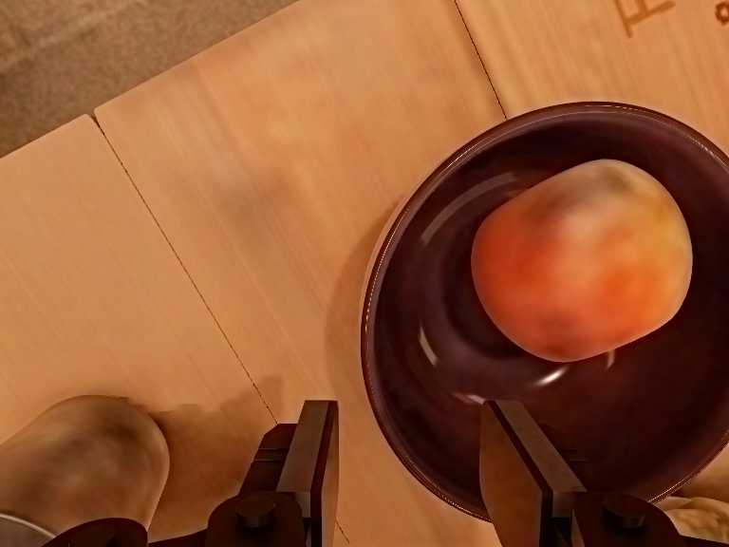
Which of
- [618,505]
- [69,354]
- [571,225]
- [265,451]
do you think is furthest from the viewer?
[69,354]

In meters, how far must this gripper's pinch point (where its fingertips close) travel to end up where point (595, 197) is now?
0.105

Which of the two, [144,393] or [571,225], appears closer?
[571,225]

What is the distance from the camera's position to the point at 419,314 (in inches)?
9.14

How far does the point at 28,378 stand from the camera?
0.747 ft

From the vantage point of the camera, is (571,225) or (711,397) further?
(711,397)

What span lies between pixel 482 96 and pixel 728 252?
0.364ft

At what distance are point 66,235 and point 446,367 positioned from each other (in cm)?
16.7

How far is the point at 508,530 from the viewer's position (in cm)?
9.6

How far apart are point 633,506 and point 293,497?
46mm

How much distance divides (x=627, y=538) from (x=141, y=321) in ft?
0.677

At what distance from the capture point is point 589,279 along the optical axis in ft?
0.544

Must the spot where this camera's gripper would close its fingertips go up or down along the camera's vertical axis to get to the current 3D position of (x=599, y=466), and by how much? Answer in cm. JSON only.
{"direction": "down", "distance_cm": 3.8}

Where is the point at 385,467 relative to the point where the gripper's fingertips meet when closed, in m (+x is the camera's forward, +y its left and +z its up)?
(0.143, 0.000, -0.053)

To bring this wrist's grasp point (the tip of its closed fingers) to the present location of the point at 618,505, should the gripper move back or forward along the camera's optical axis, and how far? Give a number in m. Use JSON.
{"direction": "back", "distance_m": 0.040}

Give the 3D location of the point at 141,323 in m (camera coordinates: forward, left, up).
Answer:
(0.229, 0.094, -0.021)

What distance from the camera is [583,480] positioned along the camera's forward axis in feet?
0.292

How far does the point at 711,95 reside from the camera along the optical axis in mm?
243

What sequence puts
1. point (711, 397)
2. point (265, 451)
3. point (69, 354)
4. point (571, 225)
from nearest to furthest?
point (265, 451), point (571, 225), point (711, 397), point (69, 354)

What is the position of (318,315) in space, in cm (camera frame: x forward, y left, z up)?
(23.8, 2.0, -1.8)

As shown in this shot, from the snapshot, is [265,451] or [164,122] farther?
[164,122]

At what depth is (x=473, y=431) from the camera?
230 mm

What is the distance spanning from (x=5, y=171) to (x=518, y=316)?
0.664 feet

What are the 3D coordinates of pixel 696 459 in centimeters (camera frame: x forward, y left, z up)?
(19.3, -11.7, -6.6)

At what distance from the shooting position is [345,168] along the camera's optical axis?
22.9 centimetres

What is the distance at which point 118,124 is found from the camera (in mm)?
216

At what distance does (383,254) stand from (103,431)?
126mm
